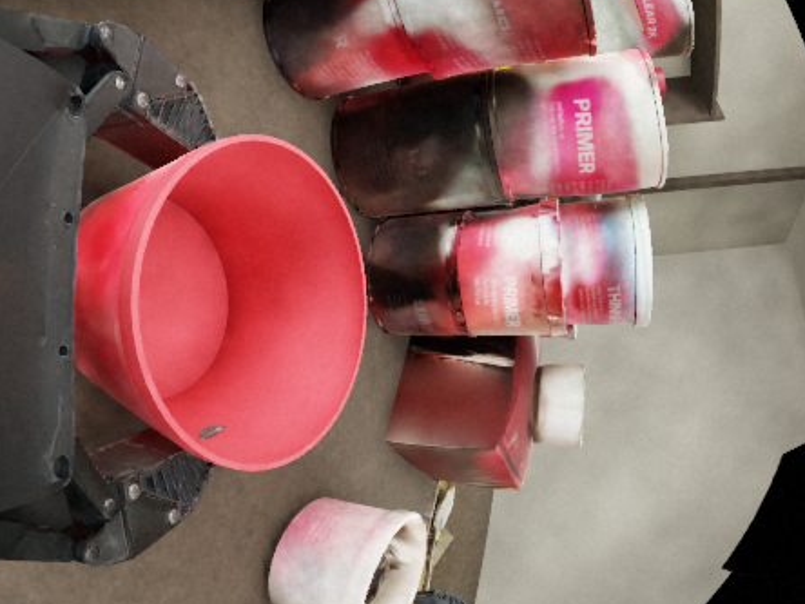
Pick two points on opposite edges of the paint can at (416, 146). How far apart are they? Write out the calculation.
Physical size ≈ 10.0 cm
Opposite edges: (404, 85), (429, 211)
Size in pixels = √((429 - 404)² + (211 - 85)²) = 128 px
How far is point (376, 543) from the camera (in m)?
0.21
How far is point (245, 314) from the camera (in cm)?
21.5
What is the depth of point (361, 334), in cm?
18.3
